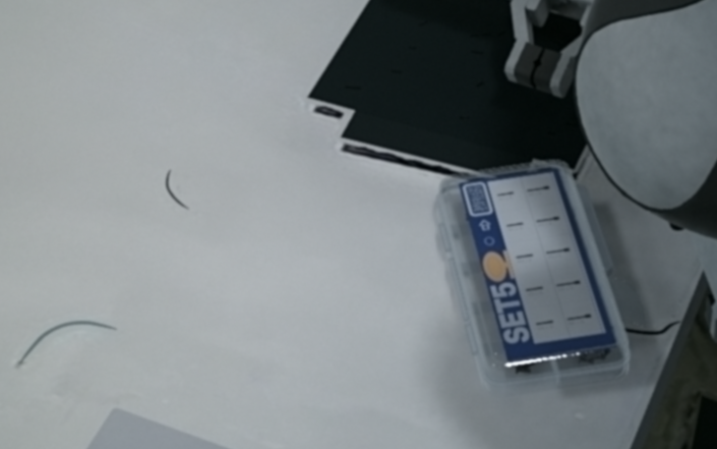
| depth to point (318, 230) (centimetres) | 96.4 |
| point (424, 217) depth from viewpoint (centimetres) | 96.8 |
| depth order point (577, 71) vs point (71, 137) - farther | point (71, 137) |
| point (333, 68) or point (598, 425) farther away | point (333, 68) |
| point (318, 230)–point (333, 68) distance (centimetres) | 12.3 |
| depth at point (115, 120) (centimetres) | 102.9 |
| est. distance point (598, 425) to point (424, 217) (centimetres) | 15.5 |
